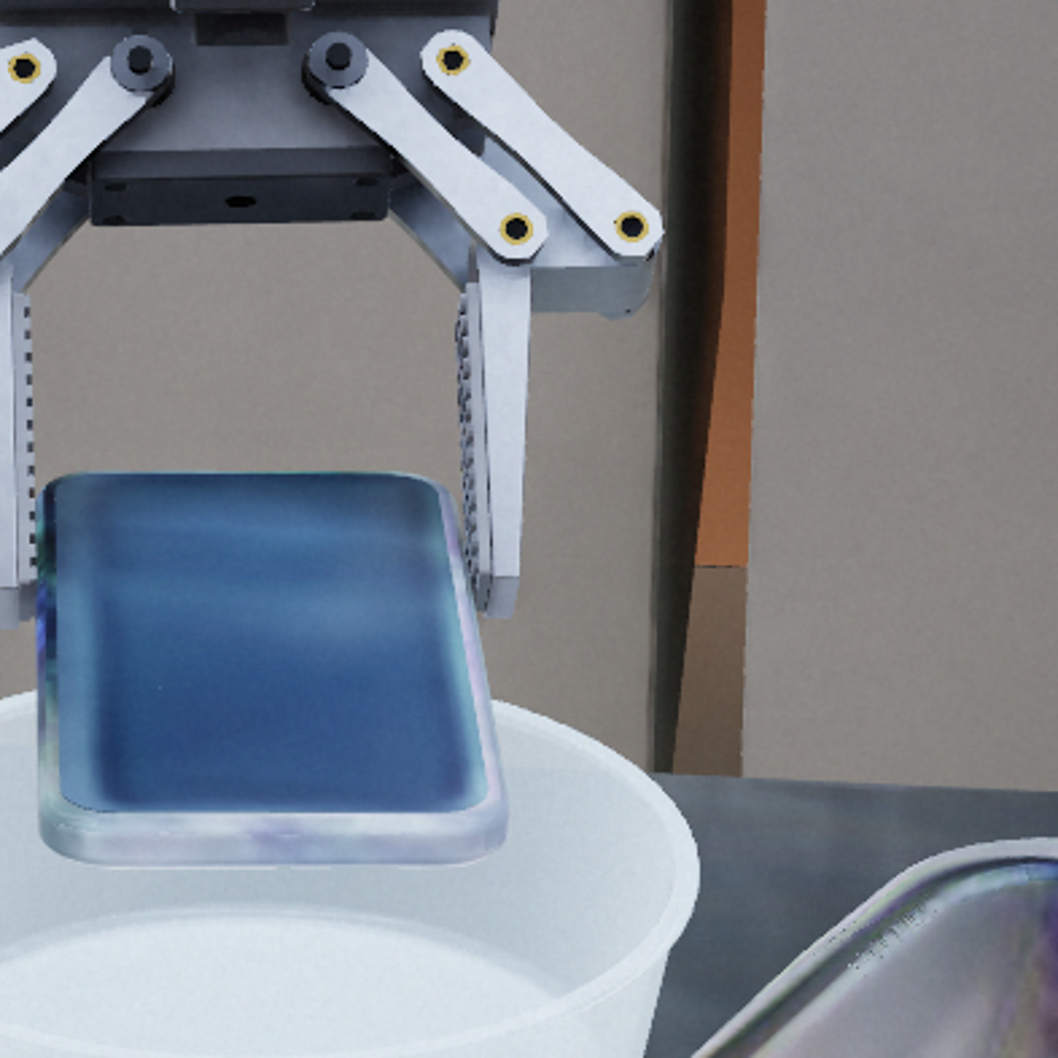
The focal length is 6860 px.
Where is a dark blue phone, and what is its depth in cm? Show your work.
Location: (262, 703)
Edges: (34, 670), (486, 670)
Span in pixels = 486 − 34 = 452 px
Real span ≈ 7.6 cm
Depth = focal length × real span ÷ span in pixels = 6860 × 7.6 ÷ 452 = 115.3 cm
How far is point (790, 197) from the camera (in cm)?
240.4
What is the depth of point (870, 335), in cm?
242.1
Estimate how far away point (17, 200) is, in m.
1.191
